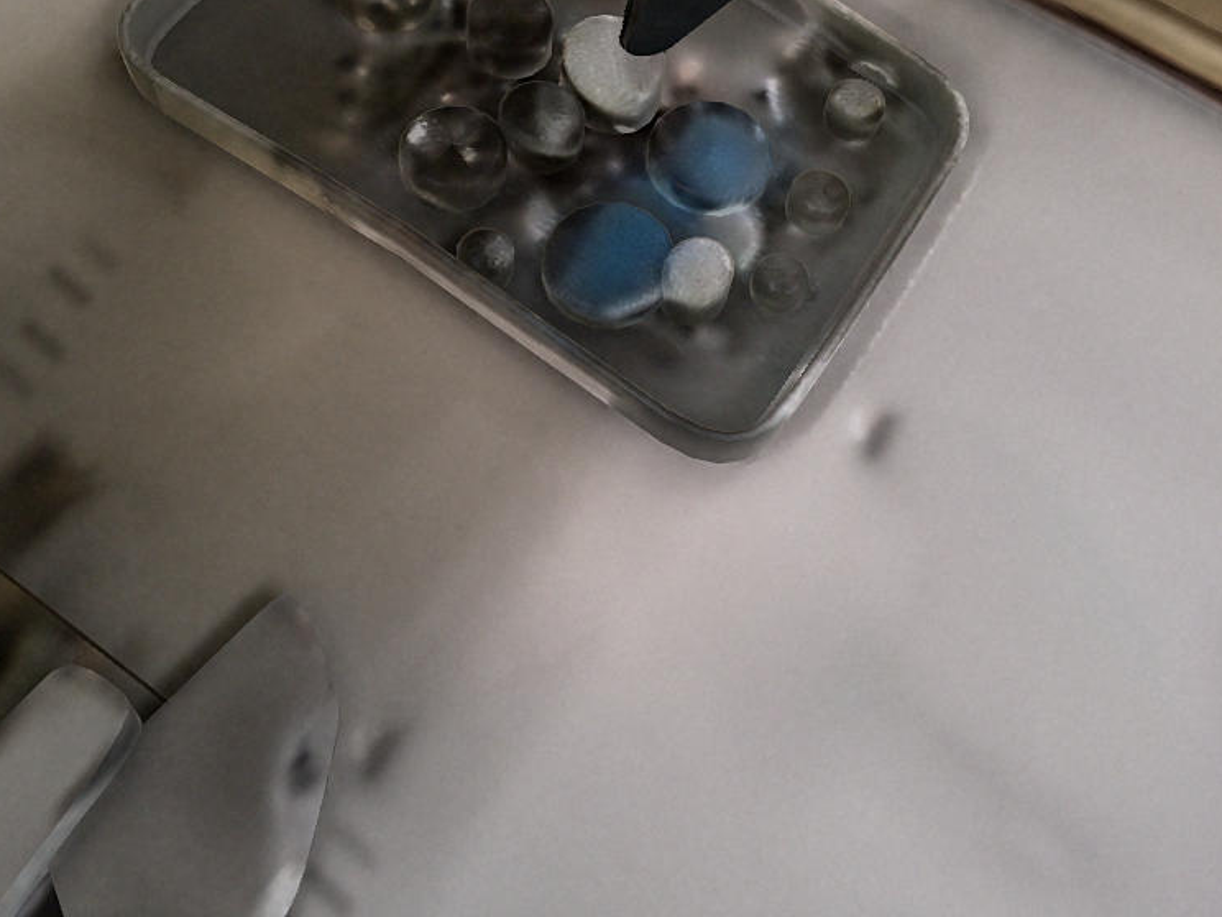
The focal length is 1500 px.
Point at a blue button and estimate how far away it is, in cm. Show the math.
Location: (595, 242)
Edge pixels: (607, 202), (607, 328)
Size in pixels = 328 - 202 = 126 px
Real size ~ 2.1 cm
Depth = focal length * real size / size in pixels = 1500 * 2.1 / 126 = 25.0 cm
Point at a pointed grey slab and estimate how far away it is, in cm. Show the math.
Location: (192, 825)
Edge pixels: (142, 731), (312, 848)
Size in pixels = sqrt((312 - 142)**2 + (848 - 731)**2) = 206 px
Real size ~ 2.7 cm
Depth = focal length * real size / size in pixels = 1500 * 2.7 / 206 = 19.7 cm
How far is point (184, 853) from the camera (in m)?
0.184
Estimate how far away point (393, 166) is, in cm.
24.1
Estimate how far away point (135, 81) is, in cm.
24.2
